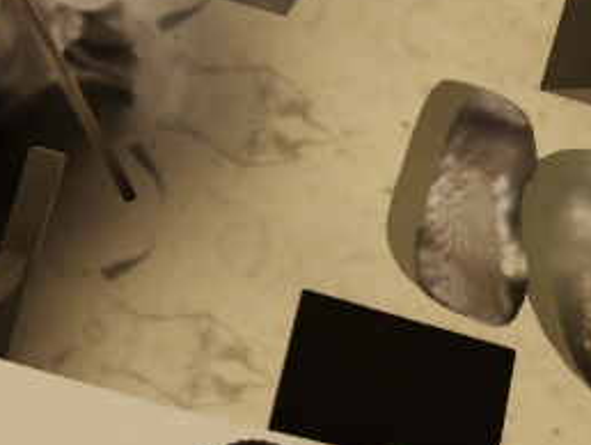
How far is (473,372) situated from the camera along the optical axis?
3.064ft

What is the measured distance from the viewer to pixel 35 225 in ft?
2.846

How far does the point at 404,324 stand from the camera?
3.030ft

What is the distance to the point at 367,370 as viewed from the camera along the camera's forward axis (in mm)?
913

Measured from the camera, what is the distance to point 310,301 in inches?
35.67

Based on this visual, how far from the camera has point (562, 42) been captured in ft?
2.813

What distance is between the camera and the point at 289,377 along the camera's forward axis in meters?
0.896

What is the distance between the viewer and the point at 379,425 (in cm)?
91.1
